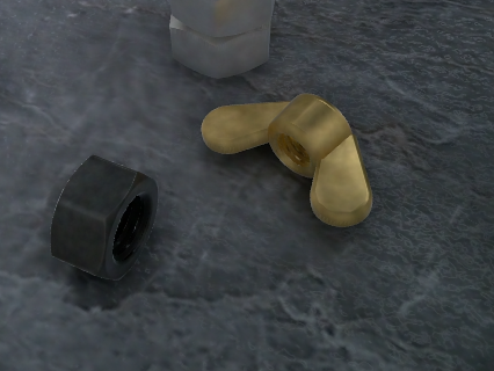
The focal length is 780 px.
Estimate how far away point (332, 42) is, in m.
0.196
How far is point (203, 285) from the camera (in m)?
0.152
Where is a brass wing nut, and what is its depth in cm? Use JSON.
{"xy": [296, 135], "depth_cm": 15.8}
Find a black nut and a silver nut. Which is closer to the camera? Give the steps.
Black nut: at (109, 191), depth: about 14.4 cm
Silver nut: at (225, 51), depth: about 18.3 cm
Compare the depths: 14.4 < 18.3
Closer: black nut
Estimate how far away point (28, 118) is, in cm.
18.7
